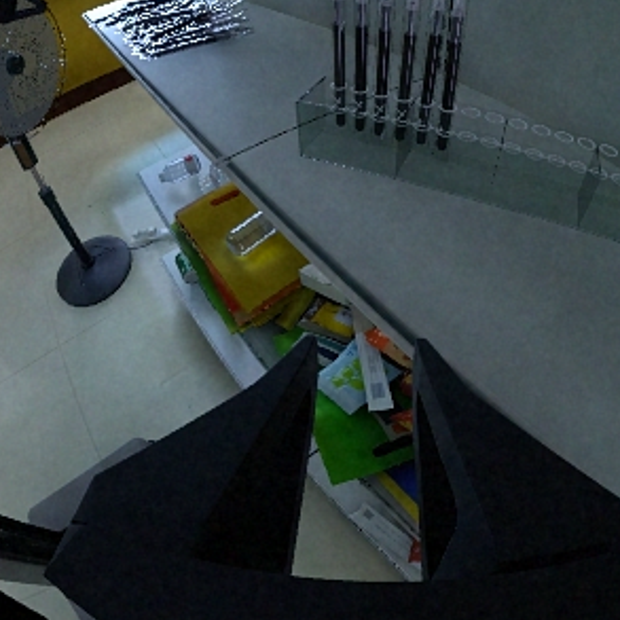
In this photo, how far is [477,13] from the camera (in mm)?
314

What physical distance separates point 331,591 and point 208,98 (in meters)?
0.451

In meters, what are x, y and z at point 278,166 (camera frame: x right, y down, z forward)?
(-0.027, -0.112, 0.318)

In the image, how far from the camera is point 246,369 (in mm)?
1229

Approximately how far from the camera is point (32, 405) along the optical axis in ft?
4.346

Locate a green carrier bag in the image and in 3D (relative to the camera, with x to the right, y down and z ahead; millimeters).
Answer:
[339, 458], at (43, 248, 674)

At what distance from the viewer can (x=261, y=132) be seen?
0.349m

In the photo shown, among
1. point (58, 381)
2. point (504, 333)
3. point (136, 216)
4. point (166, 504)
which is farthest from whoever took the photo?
point (136, 216)

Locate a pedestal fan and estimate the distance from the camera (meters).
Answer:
[1, 70], 0.807 meters

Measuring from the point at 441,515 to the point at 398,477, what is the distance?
2.034 ft

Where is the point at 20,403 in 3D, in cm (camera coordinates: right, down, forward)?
(-109.2, 40.7, 133.0)

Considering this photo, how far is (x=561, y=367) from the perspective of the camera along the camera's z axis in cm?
20.1

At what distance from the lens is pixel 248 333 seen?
86.1 centimetres

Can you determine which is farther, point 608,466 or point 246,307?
point 246,307

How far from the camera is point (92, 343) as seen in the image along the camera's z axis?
1459 millimetres

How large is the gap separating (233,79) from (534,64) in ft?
1.066

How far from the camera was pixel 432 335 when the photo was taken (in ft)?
0.733

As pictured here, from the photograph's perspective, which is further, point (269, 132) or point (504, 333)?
point (269, 132)

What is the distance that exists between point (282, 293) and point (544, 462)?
2.640ft

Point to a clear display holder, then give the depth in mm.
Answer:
[502, 151], 235 mm
